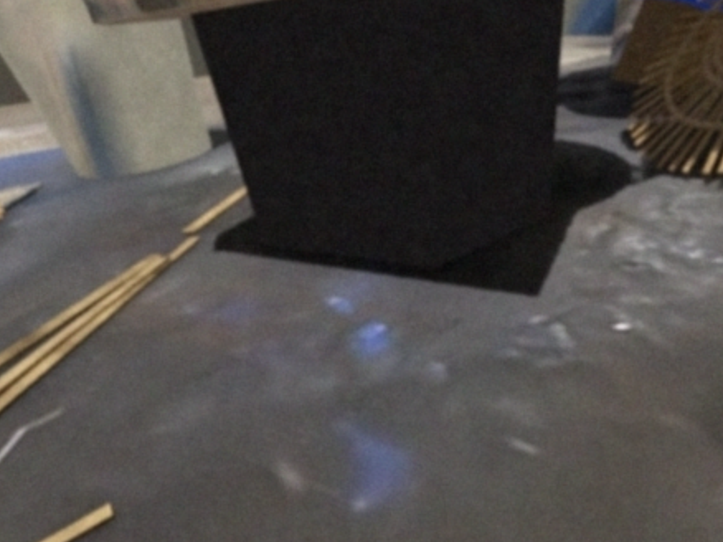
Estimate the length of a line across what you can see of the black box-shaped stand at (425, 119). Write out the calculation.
Physical size ~ 22.1 cm
Edge pixels: (234, 154), (557, 96)
Apparent size = sqrt((557 - 234)**2 + (154 - 96)**2) = 328 px
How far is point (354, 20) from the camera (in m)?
0.227
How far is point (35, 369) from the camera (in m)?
0.242
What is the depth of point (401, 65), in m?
0.229
